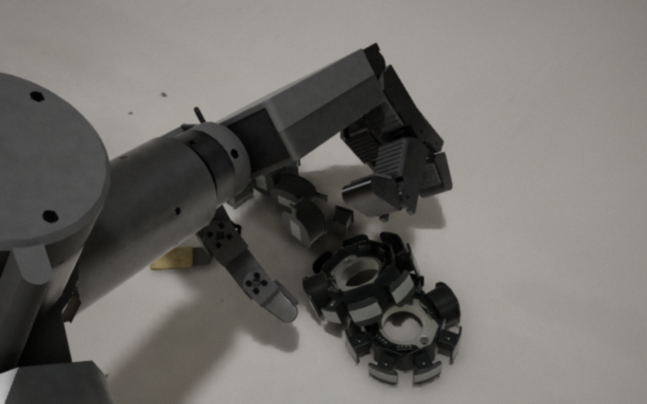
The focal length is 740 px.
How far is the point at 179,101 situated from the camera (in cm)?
71.6

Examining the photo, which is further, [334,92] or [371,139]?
[371,139]

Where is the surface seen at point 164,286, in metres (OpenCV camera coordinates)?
(-0.125, 0.067, 0.584)

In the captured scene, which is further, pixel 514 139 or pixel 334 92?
pixel 514 139

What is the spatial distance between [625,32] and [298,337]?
0.469m

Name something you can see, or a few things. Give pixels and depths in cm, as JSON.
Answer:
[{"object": "black segmented ring", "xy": [384, 257], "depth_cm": 54.3}, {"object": "dark grey rounded drum", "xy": [306, 215], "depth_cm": 57.6}, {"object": "small dark flanged block", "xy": [342, 214], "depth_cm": 60.4}]

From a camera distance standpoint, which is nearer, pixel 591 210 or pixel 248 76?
pixel 591 210

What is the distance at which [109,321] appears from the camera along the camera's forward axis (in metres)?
0.566

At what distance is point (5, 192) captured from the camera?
7.80 inches

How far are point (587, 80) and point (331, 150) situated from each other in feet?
0.850

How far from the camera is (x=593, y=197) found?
24.41 inches

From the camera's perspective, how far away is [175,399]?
524 millimetres

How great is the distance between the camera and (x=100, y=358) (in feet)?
1.793

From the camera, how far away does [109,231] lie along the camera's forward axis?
0.986ft

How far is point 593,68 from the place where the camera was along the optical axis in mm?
719

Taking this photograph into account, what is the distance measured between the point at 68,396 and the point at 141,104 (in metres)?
0.541

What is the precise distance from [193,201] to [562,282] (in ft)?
1.119

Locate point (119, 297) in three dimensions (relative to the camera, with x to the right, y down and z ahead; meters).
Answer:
(-0.160, 0.075, 0.579)
